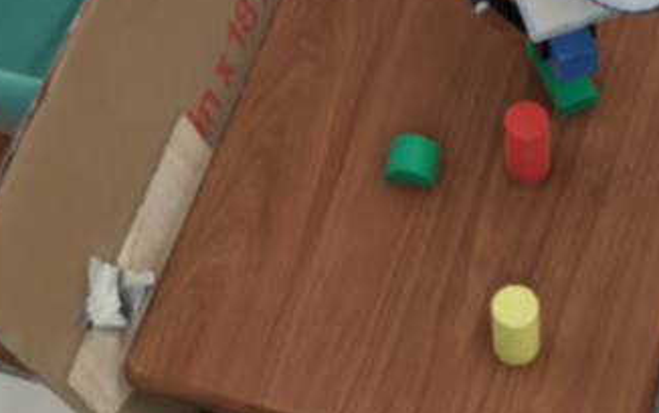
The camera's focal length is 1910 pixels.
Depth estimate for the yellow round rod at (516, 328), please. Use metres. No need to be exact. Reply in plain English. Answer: Depth: 1.2 metres.
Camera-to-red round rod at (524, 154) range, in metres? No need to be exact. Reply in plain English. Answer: It's roughly 1.3 metres from the lens.
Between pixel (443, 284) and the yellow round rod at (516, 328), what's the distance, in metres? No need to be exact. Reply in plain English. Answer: I'd say 0.1 metres.
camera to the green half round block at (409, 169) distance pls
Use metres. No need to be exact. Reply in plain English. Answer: About 1.3 metres from the camera.
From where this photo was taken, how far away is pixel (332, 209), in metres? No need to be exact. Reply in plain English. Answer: I'd say 1.3 metres.
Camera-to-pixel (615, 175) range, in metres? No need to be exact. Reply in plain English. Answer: I'd estimate 1.3 metres.
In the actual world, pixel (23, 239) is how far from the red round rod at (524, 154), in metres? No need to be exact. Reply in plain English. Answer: About 0.3 metres.
